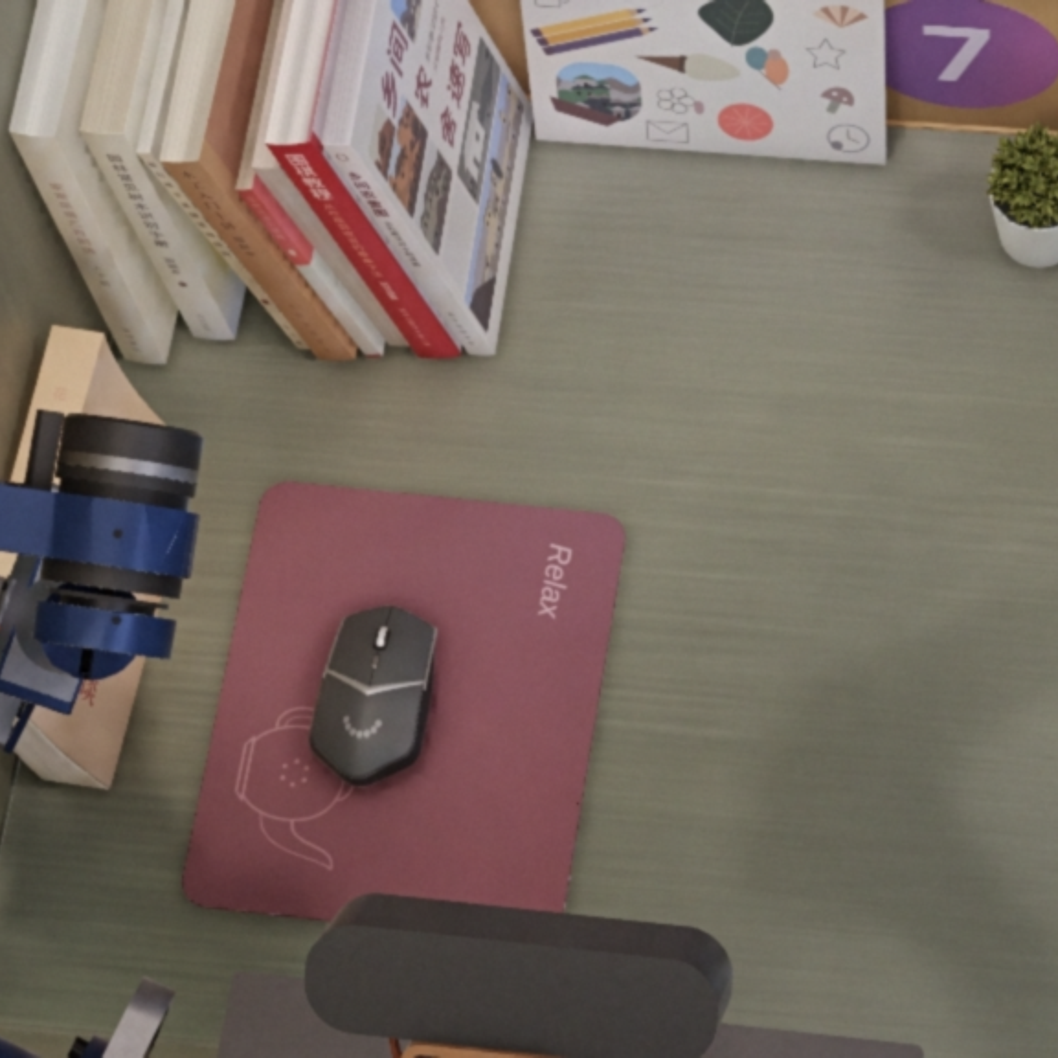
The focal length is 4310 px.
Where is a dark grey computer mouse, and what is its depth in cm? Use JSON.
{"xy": [371, 676], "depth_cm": 237.0}
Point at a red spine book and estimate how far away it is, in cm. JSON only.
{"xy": [313, 76], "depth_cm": 229.9}
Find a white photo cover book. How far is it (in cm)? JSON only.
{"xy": [410, 133], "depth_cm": 237.0}
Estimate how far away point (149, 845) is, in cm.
236.9
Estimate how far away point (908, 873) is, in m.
2.35
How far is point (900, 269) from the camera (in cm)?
251.0
